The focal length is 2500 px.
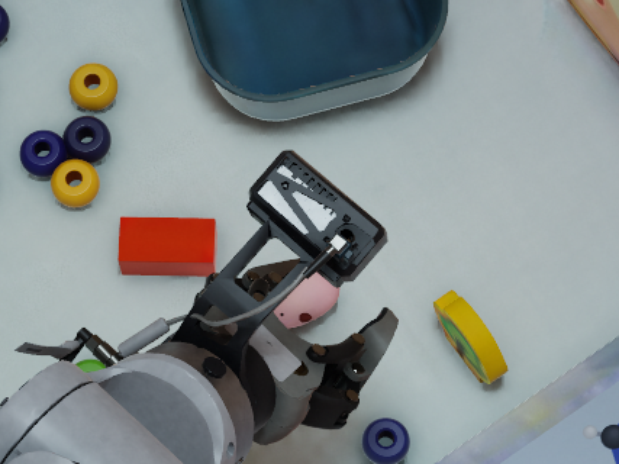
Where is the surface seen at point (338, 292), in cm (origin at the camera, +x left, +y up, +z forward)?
(-1.8, -3.7, 155.2)

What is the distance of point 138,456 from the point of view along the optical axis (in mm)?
1166

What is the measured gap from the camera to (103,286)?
62.01 inches

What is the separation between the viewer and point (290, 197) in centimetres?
125.3

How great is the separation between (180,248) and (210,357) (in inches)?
12.41

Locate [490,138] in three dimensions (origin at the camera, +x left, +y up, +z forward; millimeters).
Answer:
(-116, 60, 1604)

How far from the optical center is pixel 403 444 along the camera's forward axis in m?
1.52

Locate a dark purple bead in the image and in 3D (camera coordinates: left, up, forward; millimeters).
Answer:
(97, 148), at (134, 53, 1584)

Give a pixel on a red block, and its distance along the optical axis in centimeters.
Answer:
[150, 255], 154.9 centimeters

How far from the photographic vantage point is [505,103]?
63.43 inches

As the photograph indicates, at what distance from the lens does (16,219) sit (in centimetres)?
158.9

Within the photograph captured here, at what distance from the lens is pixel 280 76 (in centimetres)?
161.6

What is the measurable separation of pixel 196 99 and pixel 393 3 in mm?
144

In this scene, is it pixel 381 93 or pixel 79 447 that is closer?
pixel 79 447

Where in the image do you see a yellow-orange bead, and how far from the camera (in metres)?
(64, 196), 1.575 metres

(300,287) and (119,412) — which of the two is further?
(300,287)

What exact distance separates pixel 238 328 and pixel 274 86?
391 mm

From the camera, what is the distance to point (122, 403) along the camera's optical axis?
124.2cm

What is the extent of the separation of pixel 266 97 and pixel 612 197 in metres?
0.23
